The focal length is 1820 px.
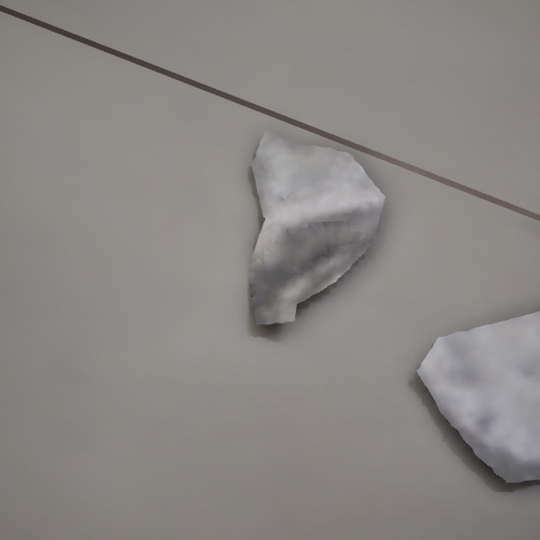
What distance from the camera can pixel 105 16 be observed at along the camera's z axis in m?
0.84

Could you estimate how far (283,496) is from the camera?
0.73 meters

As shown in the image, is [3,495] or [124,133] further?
[124,133]

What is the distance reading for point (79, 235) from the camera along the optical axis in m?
0.78

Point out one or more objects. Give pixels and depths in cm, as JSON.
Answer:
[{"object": "crumpled white paper", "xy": [326, 209], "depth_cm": 77.5}]

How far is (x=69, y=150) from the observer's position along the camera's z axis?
805 mm

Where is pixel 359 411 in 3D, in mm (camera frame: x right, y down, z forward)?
(37, 58, 746)

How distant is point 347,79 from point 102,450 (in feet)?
0.69

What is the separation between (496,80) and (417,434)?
0.18 metres

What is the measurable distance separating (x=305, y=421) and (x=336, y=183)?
0.11m

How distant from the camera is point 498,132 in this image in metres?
0.81

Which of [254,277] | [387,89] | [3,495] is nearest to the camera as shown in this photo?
[3,495]

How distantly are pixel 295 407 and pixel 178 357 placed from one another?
0.175 ft

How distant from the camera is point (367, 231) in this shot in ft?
2.53

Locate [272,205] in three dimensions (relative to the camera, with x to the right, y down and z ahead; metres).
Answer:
(0.001, -0.028, 0.789)

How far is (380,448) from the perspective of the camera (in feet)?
2.42

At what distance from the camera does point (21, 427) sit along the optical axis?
74.0 centimetres

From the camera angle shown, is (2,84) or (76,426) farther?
(2,84)
